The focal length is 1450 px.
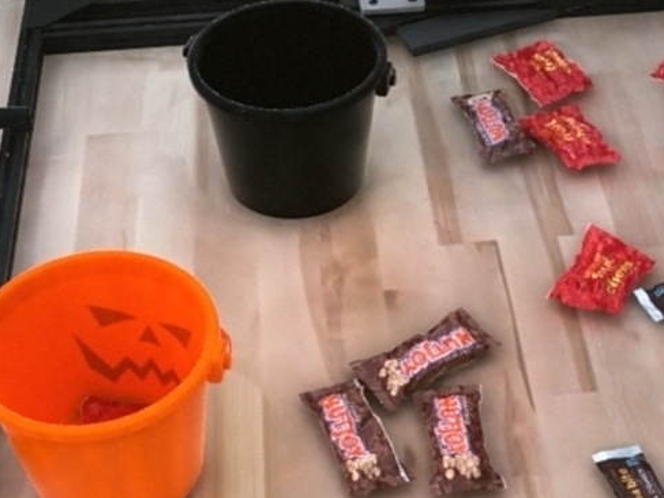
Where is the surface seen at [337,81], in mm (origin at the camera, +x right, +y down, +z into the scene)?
(4, -133, 1150)

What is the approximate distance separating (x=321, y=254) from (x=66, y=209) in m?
0.207

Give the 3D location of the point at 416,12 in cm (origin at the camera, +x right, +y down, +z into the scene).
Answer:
(7.5, -20.8, 128.1)

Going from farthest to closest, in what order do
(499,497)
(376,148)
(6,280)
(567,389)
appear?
(376,148), (6,280), (567,389), (499,497)

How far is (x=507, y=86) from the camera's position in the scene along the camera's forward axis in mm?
1226

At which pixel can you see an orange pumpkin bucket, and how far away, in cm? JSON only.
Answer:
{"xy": [90, 325], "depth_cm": 94.2}

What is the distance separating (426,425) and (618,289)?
7.12 inches

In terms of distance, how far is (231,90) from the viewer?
1141mm

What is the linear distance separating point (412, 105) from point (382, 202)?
12.5 centimetres

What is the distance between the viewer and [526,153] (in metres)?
1.160

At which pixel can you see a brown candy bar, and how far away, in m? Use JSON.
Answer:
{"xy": [353, 437], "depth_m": 0.929}

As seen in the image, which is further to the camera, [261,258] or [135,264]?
[261,258]

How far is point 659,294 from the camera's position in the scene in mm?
1023

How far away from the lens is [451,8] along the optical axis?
128.1 cm

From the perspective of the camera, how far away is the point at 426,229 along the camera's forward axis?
1.098 m

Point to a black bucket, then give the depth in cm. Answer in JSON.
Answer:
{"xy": [288, 158], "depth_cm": 106.0}

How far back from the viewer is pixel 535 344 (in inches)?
39.63

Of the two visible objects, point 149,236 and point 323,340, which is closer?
point 323,340

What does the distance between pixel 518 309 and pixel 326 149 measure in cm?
18.1

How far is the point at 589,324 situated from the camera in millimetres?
1019
